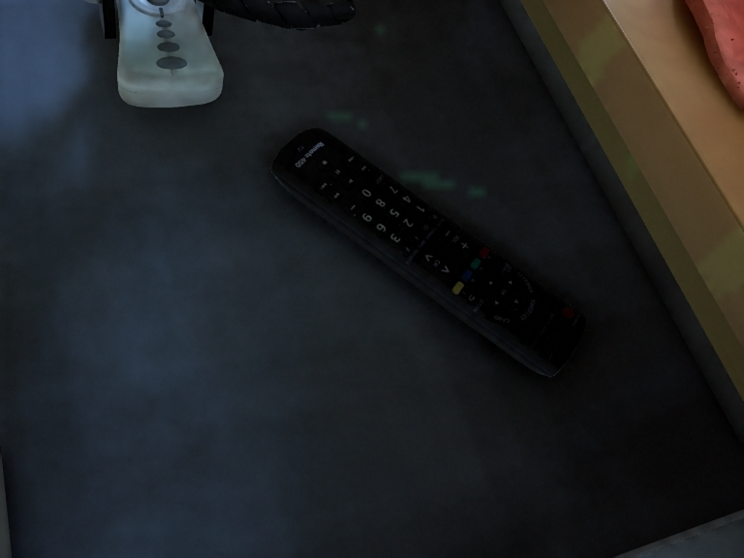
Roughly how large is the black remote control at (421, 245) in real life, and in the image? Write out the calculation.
Physical size ≈ 21.4 cm
Edge pixels: (283, 146), (573, 353)
Size in pixels = √((573 − 283)² + (353 − 146)²) = 356 px
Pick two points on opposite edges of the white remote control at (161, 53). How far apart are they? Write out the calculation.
Physical size ≈ 5.5 cm
Edge pixels: (119, 54), (214, 52)
Size in pixels = √((214 − 119)² + (54 − 52)²) = 95 px
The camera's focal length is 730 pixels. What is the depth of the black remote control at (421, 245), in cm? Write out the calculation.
Depth = focal length × physical size / size in pixels = 730 × 21.4 / 356 = 43.9 cm
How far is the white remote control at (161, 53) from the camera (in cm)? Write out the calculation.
Depth = focal length × physical size / size in pixels = 730 × 5.5 / 95 = 42.3 cm
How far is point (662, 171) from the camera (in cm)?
23.0
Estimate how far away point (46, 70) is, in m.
0.47
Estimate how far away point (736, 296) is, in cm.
21.1
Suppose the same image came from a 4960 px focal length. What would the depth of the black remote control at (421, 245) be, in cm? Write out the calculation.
Depth = focal length × physical size / size in pixels = 4960 × 21.4 / 356 = 298.2 cm
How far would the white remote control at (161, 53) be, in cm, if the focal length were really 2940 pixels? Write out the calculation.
Depth = focal length × physical size / size in pixels = 2940 × 5.5 / 95 = 170.2 cm
